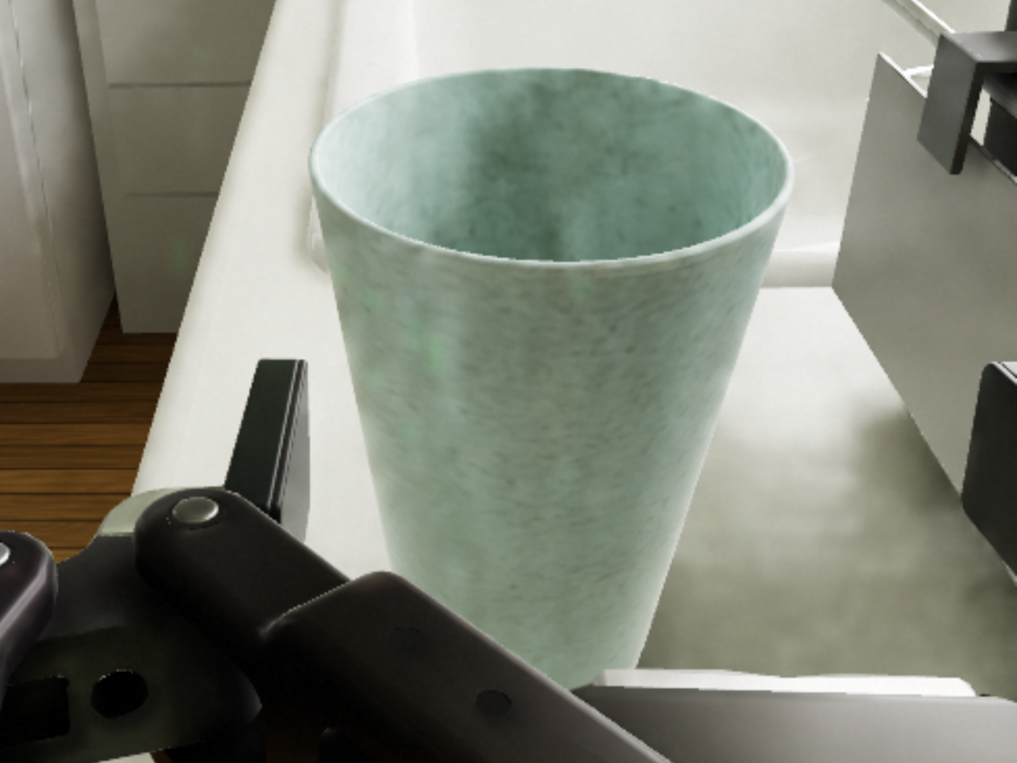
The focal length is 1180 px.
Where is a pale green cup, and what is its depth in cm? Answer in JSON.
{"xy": [560, 215], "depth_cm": 27.0}
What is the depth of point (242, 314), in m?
0.420
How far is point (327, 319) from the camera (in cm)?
41.6
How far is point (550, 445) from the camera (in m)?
0.207
